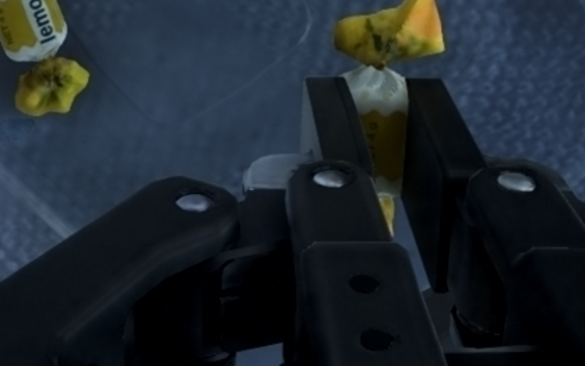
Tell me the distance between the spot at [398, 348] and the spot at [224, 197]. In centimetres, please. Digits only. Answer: 3.9
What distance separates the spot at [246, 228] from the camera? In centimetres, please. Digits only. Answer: 12.6
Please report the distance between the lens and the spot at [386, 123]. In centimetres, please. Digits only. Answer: 16.5
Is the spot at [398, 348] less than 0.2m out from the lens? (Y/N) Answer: Y.
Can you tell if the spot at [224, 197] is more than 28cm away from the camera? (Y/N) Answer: N.
